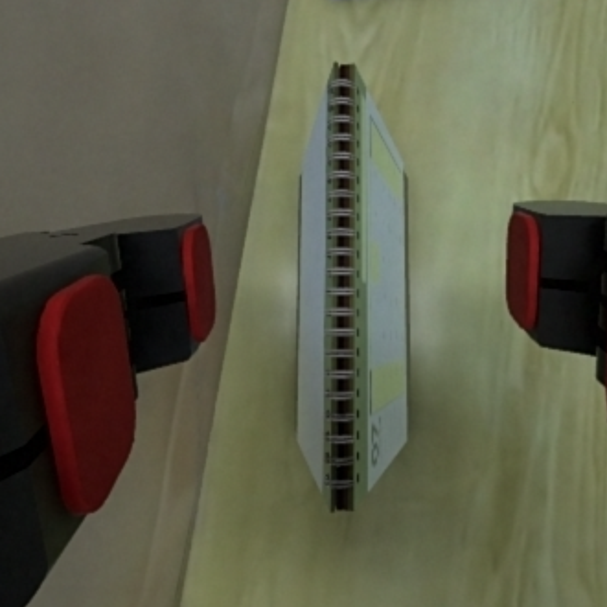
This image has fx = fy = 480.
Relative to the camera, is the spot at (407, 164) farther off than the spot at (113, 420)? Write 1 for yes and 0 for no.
1

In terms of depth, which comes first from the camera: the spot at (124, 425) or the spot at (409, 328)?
the spot at (124, 425)

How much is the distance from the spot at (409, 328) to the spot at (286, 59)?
240mm

